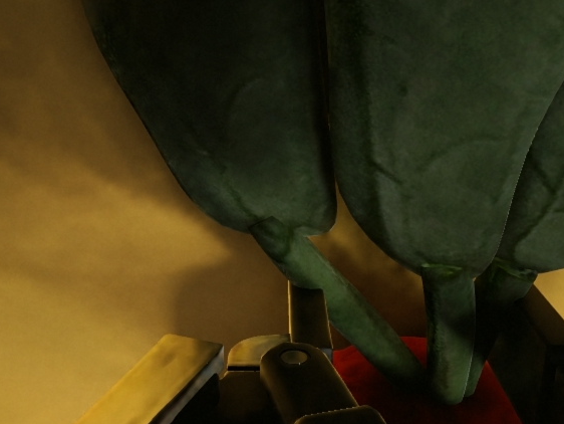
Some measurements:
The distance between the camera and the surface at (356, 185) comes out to 13 cm.
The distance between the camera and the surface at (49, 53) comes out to 15 cm.
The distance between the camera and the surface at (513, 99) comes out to 12 cm.
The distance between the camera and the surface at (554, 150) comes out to 13 cm.
